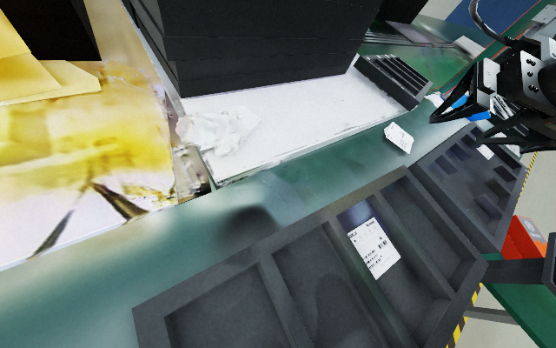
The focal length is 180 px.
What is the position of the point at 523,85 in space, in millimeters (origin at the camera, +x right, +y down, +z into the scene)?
(262, -94, 188)

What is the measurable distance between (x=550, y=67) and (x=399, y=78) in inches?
17.78

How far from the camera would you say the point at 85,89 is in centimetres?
27.3

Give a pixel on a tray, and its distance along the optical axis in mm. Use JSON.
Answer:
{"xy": [398, 92], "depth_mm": 504}

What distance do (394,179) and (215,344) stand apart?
1.237 ft

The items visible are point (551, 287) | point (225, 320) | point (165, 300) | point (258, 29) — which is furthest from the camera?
point (551, 287)

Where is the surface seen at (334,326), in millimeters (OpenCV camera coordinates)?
(70, 187, 215)

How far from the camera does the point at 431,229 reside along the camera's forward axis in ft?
1.13

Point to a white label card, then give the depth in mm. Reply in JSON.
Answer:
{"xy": [401, 139], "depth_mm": 464}

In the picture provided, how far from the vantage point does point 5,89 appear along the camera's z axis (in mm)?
231

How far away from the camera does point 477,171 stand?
509mm

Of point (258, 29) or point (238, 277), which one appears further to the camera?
point (258, 29)

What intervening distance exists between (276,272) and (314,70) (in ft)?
1.52

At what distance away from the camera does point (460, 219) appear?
1.217 ft

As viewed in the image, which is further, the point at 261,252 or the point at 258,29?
the point at 258,29

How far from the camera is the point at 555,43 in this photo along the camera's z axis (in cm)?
20.2

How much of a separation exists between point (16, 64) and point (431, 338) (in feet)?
2.14

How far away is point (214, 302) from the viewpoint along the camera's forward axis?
19.3 cm

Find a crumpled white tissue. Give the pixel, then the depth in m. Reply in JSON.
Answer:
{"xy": [233, 131], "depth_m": 0.282}

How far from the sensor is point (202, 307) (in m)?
0.19
